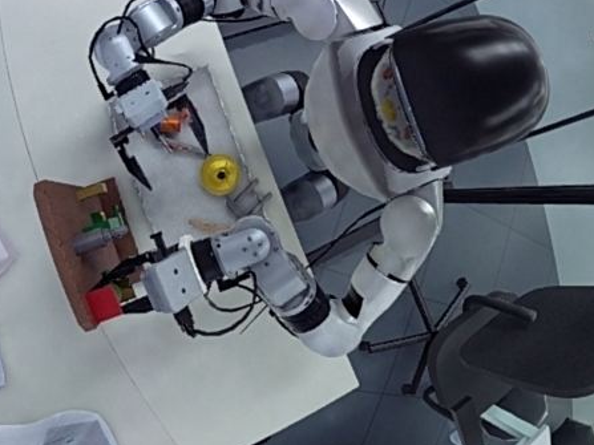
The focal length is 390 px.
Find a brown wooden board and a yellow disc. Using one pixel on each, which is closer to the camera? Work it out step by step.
Brown wooden board: pixel (64, 210), depth ≈ 35.9 cm
Yellow disc: pixel (209, 178), depth ≈ 62.1 cm
Comparison: 35.9 < 62.1
Answer: brown wooden board
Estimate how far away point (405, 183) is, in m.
0.44
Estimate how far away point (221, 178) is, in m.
0.66
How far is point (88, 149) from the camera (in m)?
0.57
